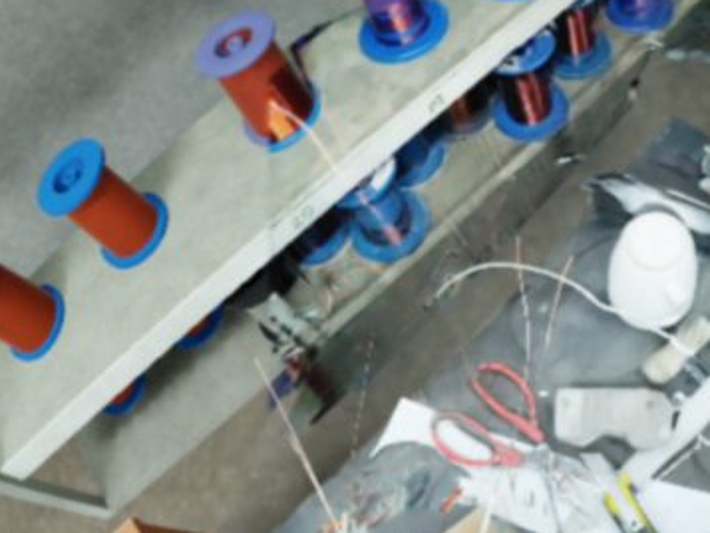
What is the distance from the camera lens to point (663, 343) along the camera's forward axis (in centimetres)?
61.1

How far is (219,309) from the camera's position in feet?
6.419

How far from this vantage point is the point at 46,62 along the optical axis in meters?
1.649

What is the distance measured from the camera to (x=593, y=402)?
0.602 m

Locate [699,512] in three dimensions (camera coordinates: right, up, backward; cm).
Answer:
(33.4, -25.5, -54.0)

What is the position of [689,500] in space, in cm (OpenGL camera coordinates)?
(32.7, -24.4, -54.9)

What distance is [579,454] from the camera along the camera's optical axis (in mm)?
600

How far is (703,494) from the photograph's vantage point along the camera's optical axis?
546mm

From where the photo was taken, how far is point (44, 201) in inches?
55.62

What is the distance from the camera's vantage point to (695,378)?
583 mm

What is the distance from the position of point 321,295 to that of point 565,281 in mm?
1204
